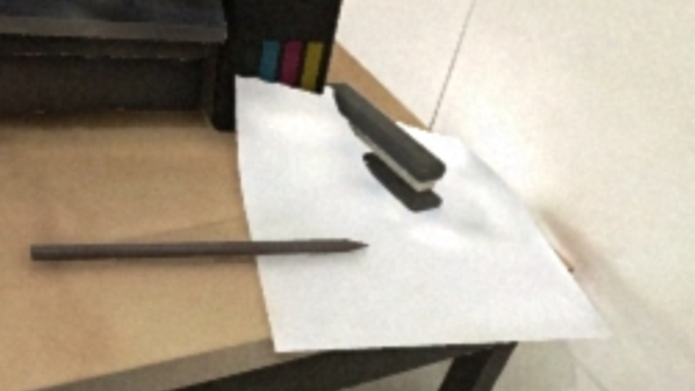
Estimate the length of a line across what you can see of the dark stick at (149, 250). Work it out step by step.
Actual size ~ 18.1 cm
Edge pixels: (31, 253), (368, 245)
Size in pixels = sqrt((368 - 31)**2 + (253 - 245)**2) = 337 px
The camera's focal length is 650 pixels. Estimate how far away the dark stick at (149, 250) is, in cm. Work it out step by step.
Distance from the camera = focal length * actual size / size in pixels = 650 * 18.1 / 337 = 34.9 cm
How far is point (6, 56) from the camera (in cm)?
39.6
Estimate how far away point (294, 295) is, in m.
0.358
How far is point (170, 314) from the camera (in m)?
0.327
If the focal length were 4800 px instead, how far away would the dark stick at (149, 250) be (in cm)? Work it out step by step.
Distance from the camera = focal length * actual size / size in pixels = 4800 * 18.1 / 337 = 257.8 cm
